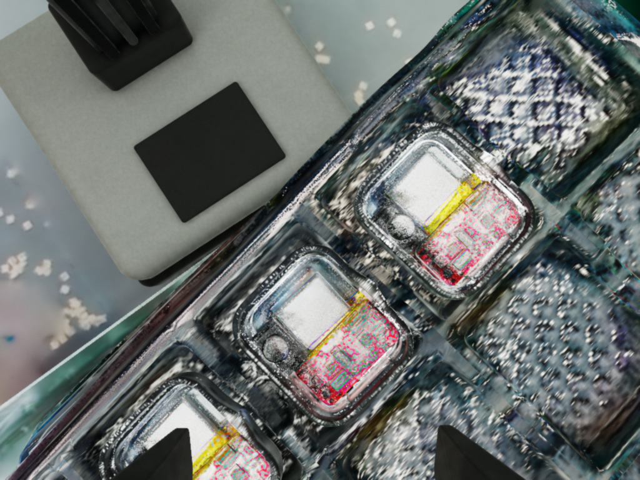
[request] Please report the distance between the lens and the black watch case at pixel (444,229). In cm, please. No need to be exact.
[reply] Somewhere near 14 cm.
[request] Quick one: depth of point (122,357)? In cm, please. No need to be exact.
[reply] Approximately 15 cm.
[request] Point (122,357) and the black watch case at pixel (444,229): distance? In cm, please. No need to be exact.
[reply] Best guess: 10 cm.
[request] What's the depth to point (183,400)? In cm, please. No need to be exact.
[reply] I'd say 14 cm.
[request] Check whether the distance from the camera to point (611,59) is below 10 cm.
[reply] no
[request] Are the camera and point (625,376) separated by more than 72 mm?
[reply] yes
